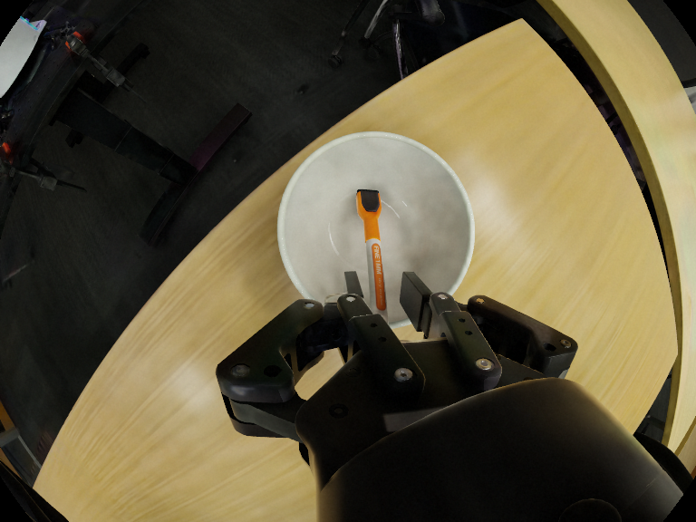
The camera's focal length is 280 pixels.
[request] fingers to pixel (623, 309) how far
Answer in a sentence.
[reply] I'd put it at 38.9cm.
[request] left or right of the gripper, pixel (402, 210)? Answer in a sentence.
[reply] I'm going with right.
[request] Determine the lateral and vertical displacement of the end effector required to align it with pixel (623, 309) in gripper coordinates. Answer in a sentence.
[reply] The gripper should go 37.9cm right and 8.0cm down.
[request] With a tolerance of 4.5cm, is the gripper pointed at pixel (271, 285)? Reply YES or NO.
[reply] NO
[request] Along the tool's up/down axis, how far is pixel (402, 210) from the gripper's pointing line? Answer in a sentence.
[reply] Move 3.7cm up.
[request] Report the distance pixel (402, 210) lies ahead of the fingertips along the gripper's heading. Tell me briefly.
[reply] Roughly 6.5cm.
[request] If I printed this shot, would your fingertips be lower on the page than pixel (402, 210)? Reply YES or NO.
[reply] YES.
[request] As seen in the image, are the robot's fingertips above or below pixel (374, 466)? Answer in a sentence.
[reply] In the image, the robot's fingertips are above pixel (374, 466).
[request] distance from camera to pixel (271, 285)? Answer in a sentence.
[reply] That's 22.9cm.
